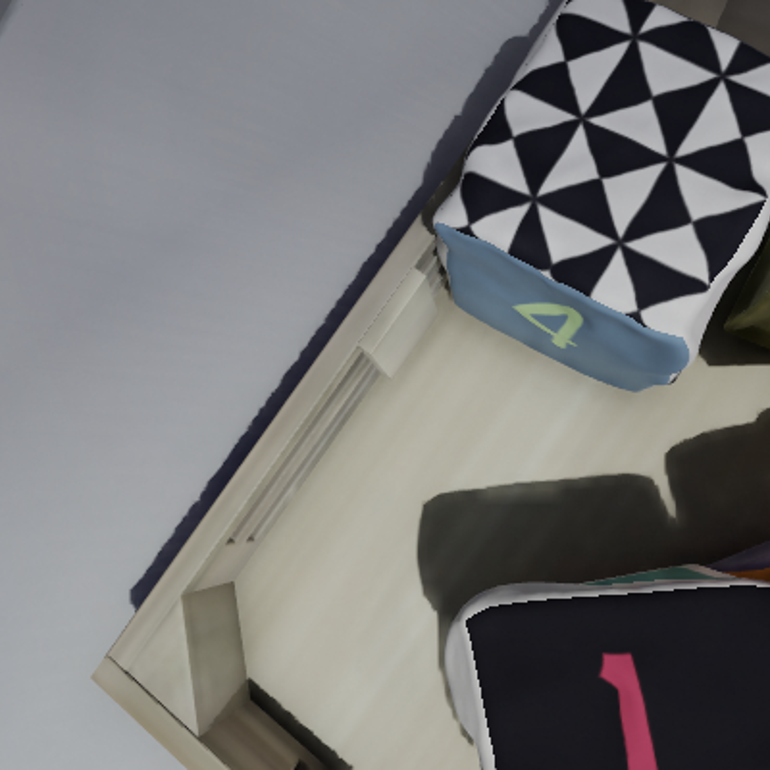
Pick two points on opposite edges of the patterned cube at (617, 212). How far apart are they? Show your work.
Physical span ≈ 10.3 cm
Endpoints: (544, 356), (713, 27)
Span in the image = √((713 − 544)² + (356 − 27)²) = 370 px
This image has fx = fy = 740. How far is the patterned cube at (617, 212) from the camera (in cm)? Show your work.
Depth = focal length × physical span / span in the image = 740 × 10.3 / 370 = 20.6 cm
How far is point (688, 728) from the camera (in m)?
0.17
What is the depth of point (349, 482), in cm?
27.5
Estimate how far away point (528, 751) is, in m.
0.18
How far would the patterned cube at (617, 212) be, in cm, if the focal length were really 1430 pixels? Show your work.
Depth = focal length × physical span / span in the image = 1430 × 10.3 / 370 = 39.8 cm
